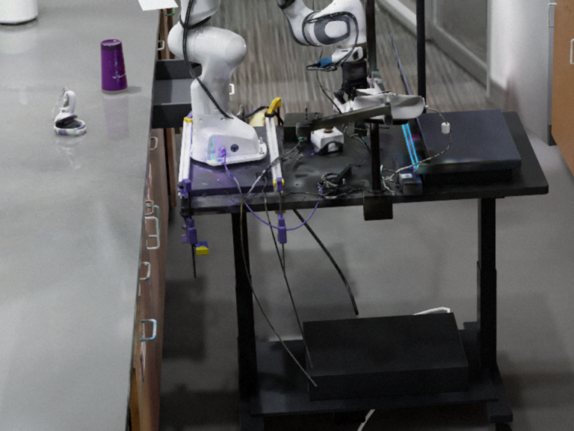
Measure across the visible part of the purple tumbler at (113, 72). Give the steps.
Actual span ≈ 17.2 cm
Edge pixels: (113, 39), (114, 94)
Apparent span = √((114 − 113)² + (94 − 39)²) = 55 px
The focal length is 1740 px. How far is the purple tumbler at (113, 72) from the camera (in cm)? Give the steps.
Distance from the camera = focal length × actual span / apparent span = 1740 × 17.2 / 55 = 544.1 cm
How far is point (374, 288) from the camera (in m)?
6.22
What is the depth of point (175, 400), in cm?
550.8
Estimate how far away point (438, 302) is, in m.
6.09
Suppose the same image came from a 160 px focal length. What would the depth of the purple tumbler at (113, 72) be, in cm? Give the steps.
Distance from the camera = focal length × actual span / apparent span = 160 × 17.2 / 55 = 50.0 cm
